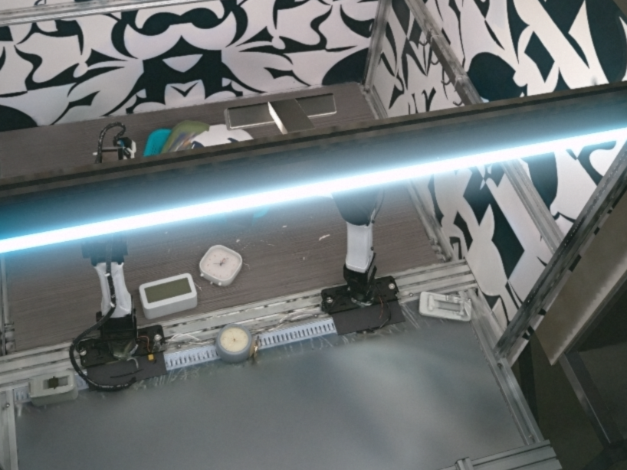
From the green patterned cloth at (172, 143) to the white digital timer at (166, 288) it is 0.4 m.
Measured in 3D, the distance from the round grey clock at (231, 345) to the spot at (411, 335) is 0.5 m.
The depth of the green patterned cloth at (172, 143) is 2.1 m.
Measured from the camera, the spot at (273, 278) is 2.0 m away.
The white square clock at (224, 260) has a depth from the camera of 2.0 m.
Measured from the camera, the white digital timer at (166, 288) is 1.9 m away.
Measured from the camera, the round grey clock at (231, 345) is 1.9 m away.
